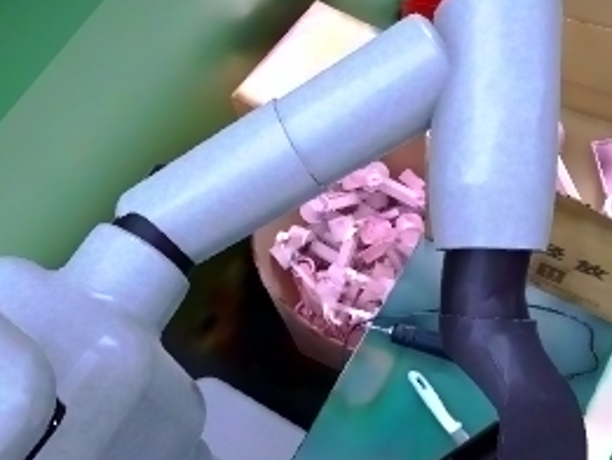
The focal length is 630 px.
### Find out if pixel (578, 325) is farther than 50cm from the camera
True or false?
true

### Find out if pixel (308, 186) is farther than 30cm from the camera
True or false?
true

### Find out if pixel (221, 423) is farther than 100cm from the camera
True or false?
true

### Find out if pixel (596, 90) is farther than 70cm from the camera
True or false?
true

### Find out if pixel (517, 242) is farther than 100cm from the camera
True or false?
false

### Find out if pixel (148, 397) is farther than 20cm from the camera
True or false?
true

